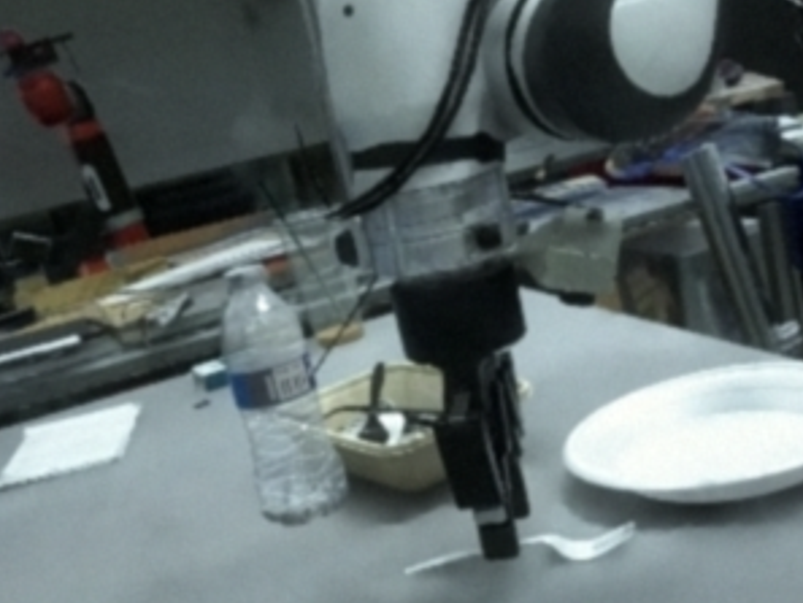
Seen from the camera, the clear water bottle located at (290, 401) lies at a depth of 0.788 m.
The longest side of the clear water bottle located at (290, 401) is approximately 0.179 m.
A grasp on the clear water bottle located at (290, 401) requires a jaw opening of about 0.058 m.
